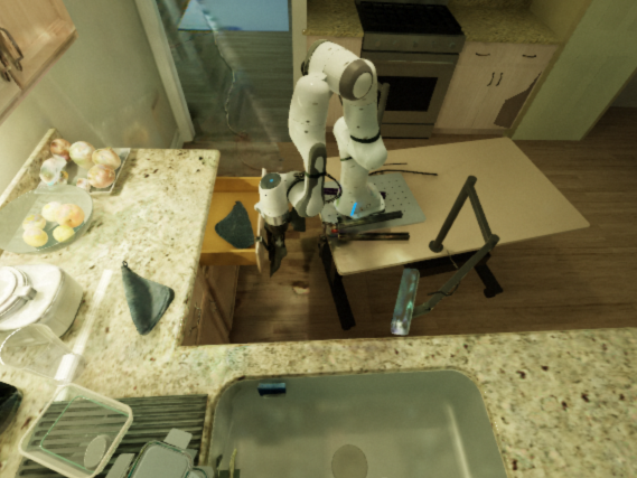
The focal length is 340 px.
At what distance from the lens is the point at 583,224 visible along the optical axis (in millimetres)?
1520

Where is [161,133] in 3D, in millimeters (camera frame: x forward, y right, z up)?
(2551, -1172, 793)

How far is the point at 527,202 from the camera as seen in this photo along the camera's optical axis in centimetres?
159.5

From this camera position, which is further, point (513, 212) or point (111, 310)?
point (513, 212)

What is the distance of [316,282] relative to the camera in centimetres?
217.6

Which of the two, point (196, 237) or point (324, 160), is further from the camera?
point (196, 237)

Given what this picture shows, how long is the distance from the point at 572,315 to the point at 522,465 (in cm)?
167.7

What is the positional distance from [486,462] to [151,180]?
4.973ft

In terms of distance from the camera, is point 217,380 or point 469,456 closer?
point 217,380

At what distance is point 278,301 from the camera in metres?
2.087

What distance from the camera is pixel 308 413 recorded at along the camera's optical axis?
1.110 metres

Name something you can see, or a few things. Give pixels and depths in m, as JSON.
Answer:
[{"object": "dark blue-grey cloth", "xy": [237, 223], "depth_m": 1.475}, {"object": "clear plastic cup", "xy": [35, 355], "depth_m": 0.890}, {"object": "clear glass food container", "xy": [46, 421], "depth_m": 0.837}]

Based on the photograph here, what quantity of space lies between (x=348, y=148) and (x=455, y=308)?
1402 millimetres

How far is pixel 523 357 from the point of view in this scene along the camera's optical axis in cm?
100.6

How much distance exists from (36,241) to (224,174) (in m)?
1.716

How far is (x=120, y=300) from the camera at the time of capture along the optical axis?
1.075m

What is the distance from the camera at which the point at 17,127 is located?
49.32 inches

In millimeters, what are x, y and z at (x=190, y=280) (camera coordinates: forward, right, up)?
(1129, -421, -136)
